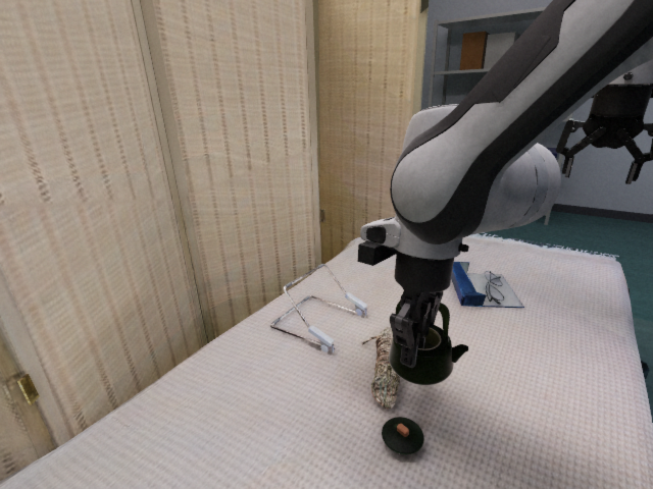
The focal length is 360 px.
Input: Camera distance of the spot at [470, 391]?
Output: 60.9 centimeters.
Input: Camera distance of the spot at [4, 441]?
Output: 53.0 centimeters.
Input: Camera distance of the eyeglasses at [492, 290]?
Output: 86.6 centimeters.
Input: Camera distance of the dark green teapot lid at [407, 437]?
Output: 51.3 centimeters.
